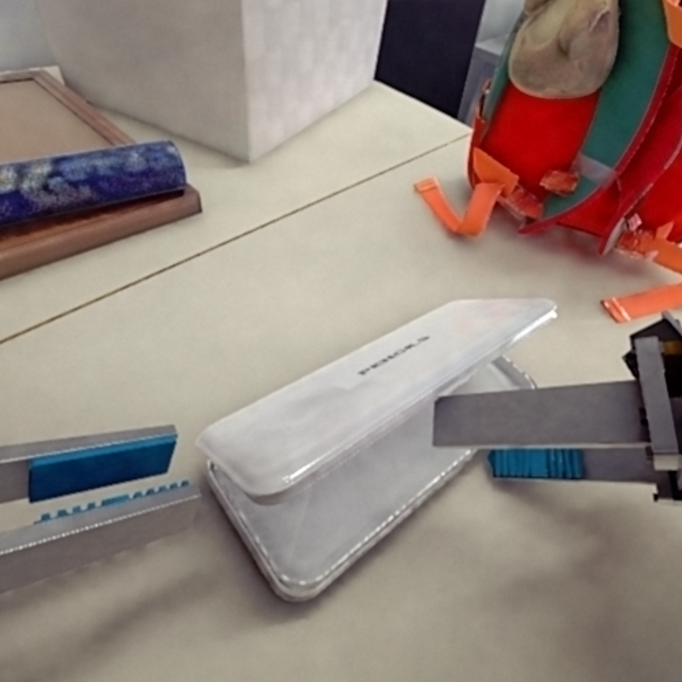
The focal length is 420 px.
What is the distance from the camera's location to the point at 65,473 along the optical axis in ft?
0.52

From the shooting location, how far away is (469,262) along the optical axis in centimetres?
38.1

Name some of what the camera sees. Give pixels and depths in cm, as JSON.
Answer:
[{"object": "blue patterned roll", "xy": [66, 178], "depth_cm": 30.1}]

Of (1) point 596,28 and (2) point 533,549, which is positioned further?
(1) point 596,28

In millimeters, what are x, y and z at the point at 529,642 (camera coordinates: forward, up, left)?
(188, -144, -91)

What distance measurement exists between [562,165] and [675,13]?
0.14 meters

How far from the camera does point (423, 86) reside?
3.069 feet

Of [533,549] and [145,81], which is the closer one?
[533,549]

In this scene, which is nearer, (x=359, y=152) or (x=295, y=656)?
(x=295, y=656)

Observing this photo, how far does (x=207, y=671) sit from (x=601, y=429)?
0.18 m

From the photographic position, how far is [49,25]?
441 mm

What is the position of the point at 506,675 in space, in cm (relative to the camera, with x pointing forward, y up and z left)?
(17.9, -15.1, -7.6)

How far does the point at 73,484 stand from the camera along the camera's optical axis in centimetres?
16.3

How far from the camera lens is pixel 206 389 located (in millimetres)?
262

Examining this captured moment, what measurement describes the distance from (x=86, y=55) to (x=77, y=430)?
0.41 meters

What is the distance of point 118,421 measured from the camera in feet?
0.80

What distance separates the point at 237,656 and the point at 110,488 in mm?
101

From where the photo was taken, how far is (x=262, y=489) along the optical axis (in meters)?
0.14
